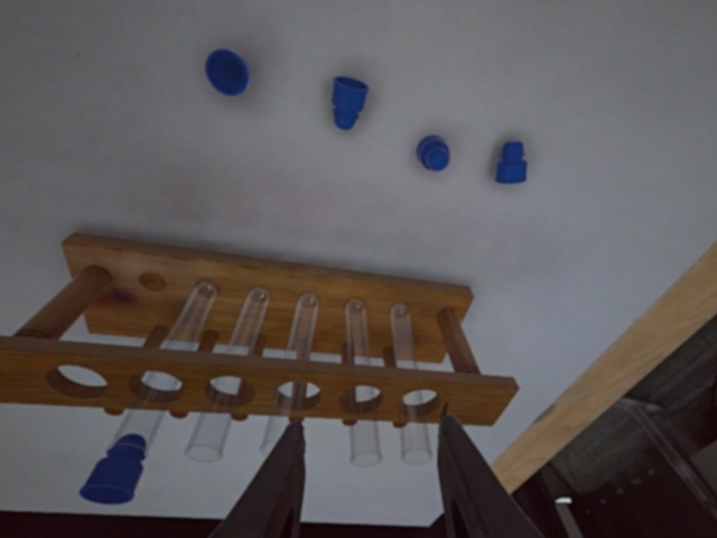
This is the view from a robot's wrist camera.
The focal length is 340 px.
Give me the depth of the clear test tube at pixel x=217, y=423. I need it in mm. about 142 millimeters
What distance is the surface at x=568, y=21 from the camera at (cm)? about 15.0 centimeters
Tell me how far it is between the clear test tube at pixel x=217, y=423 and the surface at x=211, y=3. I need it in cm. about 17.0 centimeters
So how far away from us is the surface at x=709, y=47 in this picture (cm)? about 15.8 centimeters
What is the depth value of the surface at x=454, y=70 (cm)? about 16.0 centimeters
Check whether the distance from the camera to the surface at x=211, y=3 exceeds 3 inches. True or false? true
